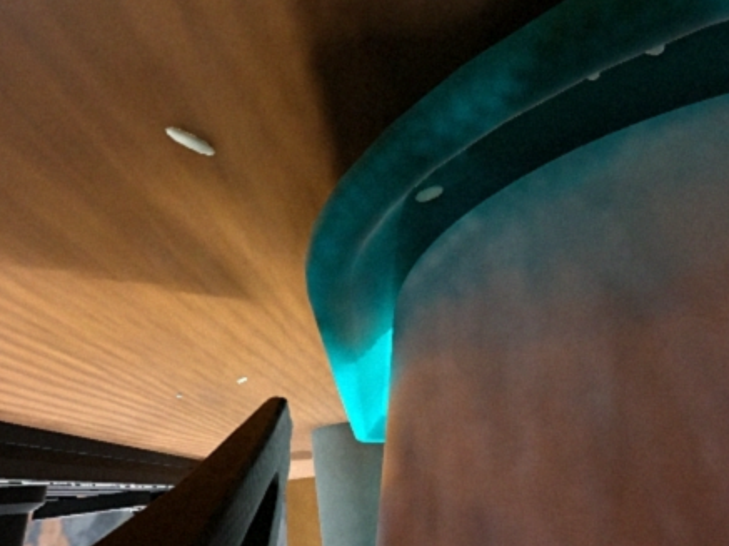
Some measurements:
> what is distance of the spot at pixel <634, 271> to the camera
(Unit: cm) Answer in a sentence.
In camera coordinates, the spot at pixel <634, 271> has a depth of 4.4cm.
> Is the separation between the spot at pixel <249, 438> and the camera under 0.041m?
No
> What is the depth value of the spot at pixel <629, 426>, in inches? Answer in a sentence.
The range from the camera to the spot at pixel <629, 426> is 1.5in.
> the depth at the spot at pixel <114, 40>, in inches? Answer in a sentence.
In this image, the depth of the spot at pixel <114, 40> is roughly 1.9in.
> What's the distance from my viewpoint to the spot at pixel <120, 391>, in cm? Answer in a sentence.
The z-distance from the camera to the spot at pixel <120, 391> is 17.6cm.
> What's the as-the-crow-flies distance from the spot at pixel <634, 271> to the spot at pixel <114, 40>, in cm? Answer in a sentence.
A string stretched from the spot at pixel <634, 271> to the spot at pixel <114, 40> would measure 6.0cm.
